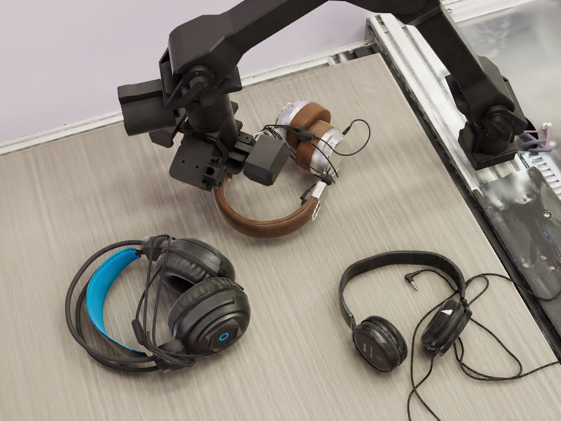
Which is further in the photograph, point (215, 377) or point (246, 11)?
point (215, 377)

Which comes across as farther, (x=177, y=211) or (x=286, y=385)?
(x=177, y=211)

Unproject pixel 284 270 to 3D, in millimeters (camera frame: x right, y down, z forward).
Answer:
(5, 80, 1188)

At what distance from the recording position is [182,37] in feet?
3.326

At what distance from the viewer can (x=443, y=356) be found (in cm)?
110.9

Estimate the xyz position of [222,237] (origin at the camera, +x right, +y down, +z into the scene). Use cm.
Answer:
(-7.9, 3.7, 122.1)

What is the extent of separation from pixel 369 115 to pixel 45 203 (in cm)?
49.2

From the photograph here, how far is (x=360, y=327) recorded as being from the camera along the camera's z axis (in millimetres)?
1069

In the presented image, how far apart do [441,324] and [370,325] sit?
84mm

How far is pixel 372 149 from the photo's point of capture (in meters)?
1.300

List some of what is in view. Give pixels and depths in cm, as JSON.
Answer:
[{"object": "black headphones", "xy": [207, 294], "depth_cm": 105.4}, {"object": "brown headphones", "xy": [317, 153], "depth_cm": 120.1}, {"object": "black audio equipment", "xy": [411, 275], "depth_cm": 116.9}]

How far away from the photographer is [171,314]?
106.7 cm

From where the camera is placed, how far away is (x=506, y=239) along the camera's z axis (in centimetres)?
120.1

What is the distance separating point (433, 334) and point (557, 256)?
0.236m

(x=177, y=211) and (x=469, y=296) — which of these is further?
(x=177, y=211)

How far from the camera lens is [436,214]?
1231mm

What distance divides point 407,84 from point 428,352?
455mm

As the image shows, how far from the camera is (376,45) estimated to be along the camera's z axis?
1.437 m
